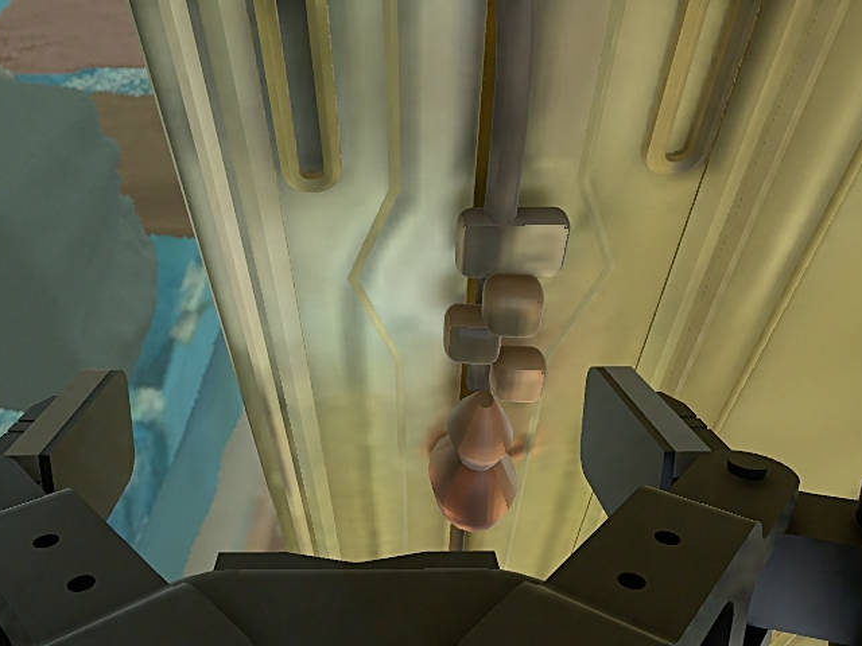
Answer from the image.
Work out how much the end effector should move sideways and vertically to point at the spot at pixel (381, 478).
Right: 0.013 m / down: 0.128 m
my fingertips and the spot at pixel (213, 315): how far apart?
About 0.131 m
How far ahead along the tool axis is the spot at pixel (381, 478) from the TCP?
About 0.203 m
left/right distance from the fingertips to the spot at pixel (610, 354)
Right: 0.102 m
